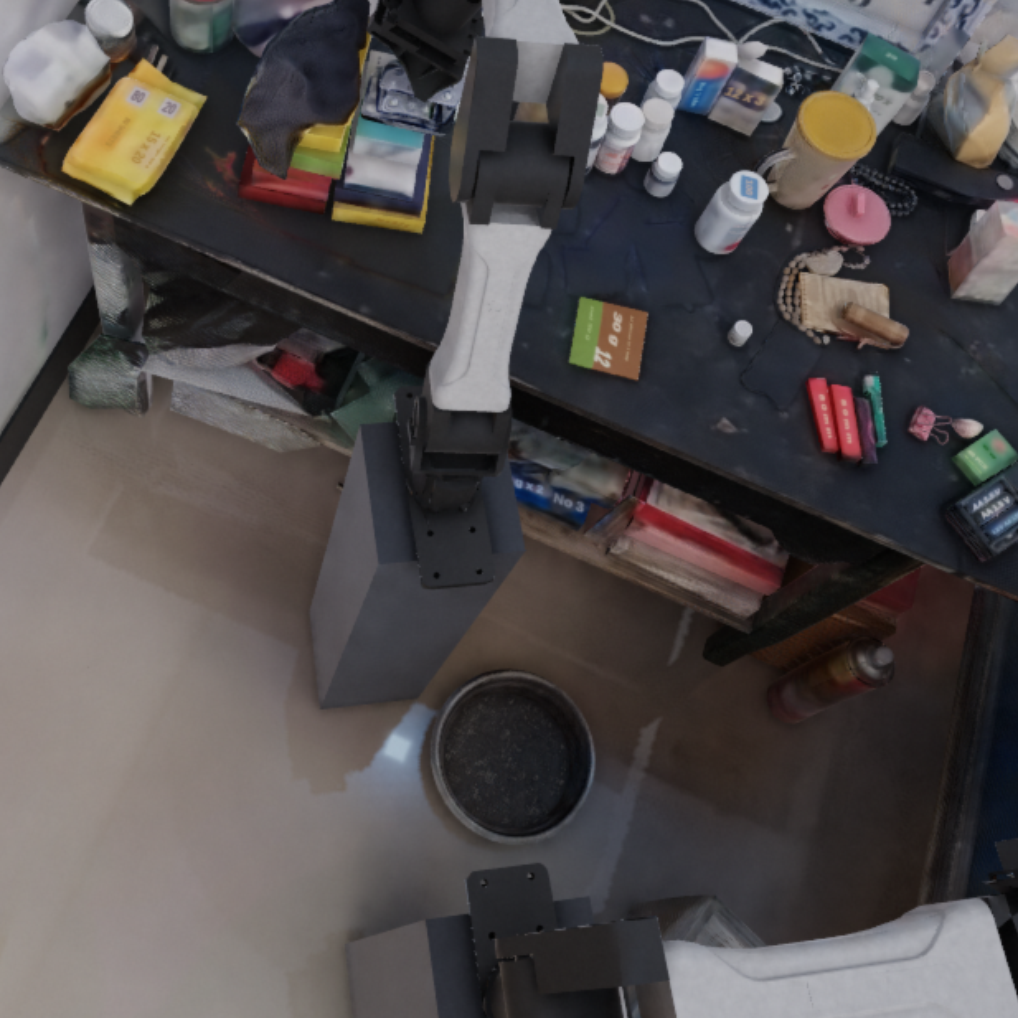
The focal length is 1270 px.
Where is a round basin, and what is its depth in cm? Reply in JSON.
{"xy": [532, 743], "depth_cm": 179.2}
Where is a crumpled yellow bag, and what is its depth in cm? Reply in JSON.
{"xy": [1000, 76], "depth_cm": 138.5}
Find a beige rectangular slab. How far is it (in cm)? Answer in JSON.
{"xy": [815, 312], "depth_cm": 133.9}
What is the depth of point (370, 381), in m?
1.684
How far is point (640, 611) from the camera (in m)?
1.902
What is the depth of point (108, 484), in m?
1.884
